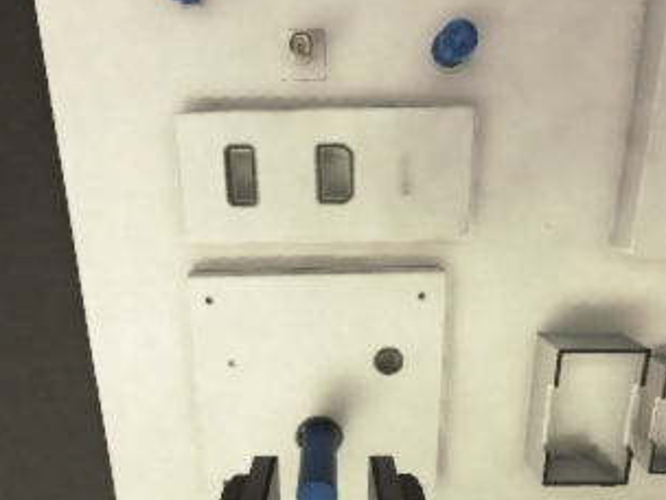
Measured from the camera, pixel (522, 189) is 20 cm away.
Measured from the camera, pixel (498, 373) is 21 cm away.
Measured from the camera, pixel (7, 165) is 20 cm away.
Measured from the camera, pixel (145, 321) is 20 cm away.
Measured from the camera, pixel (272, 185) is 19 cm away.
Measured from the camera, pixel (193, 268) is 20 cm away.
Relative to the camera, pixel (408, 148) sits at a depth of 18 cm.
